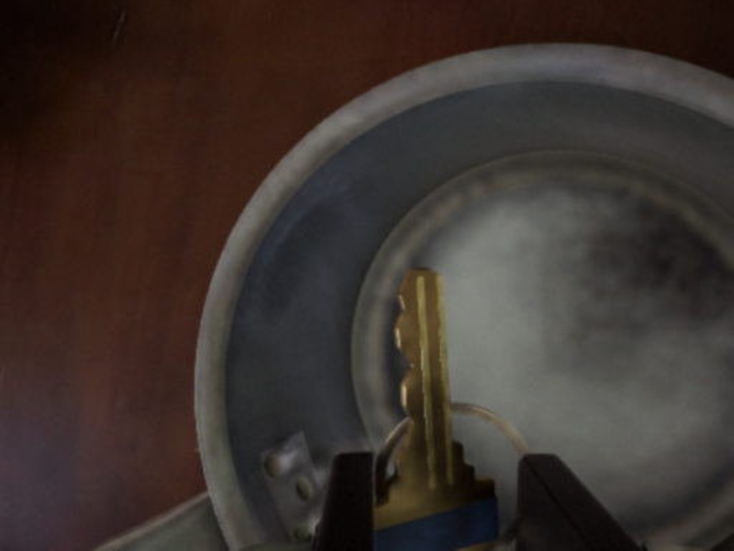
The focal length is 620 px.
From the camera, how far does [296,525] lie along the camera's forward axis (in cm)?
16.7

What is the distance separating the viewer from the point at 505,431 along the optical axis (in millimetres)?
100

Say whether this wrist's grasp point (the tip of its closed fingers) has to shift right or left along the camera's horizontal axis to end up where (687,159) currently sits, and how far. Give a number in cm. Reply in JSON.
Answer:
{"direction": "right", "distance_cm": 6.4}

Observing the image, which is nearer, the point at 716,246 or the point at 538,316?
the point at 716,246

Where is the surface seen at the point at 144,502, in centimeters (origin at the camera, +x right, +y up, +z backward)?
(-9.9, -10.1, -27.4)

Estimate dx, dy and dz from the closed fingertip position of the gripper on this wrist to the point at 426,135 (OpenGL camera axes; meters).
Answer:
(0.002, 0.074, -0.049)

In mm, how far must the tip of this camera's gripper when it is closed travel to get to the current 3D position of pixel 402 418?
114

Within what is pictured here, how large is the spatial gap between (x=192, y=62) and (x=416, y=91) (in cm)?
15.4

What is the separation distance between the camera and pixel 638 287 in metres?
0.185

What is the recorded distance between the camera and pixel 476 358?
205 mm

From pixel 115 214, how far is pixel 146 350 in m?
0.061

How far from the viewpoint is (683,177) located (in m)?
0.166

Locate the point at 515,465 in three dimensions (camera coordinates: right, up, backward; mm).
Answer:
(49, -62, -202)

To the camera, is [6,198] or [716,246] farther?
[6,198]

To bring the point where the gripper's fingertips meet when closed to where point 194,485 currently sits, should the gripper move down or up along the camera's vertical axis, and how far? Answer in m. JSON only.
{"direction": "down", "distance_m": 0.050}

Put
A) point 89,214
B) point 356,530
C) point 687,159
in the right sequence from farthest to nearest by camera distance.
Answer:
point 89,214, point 687,159, point 356,530

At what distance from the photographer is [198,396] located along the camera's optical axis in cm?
15.5

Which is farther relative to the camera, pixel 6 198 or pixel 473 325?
pixel 6 198

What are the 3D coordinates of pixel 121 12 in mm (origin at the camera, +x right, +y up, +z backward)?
(-105, 113, -264)

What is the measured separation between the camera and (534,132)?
164 mm

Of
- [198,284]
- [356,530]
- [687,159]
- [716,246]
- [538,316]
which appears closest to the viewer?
[356,530]

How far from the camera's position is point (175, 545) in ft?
0.543

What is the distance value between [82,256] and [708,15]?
259mm

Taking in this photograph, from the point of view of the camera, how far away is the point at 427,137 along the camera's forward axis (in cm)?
15.5

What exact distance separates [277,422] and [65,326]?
0.162 metres

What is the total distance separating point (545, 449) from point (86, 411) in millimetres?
206

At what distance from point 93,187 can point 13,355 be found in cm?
9.7
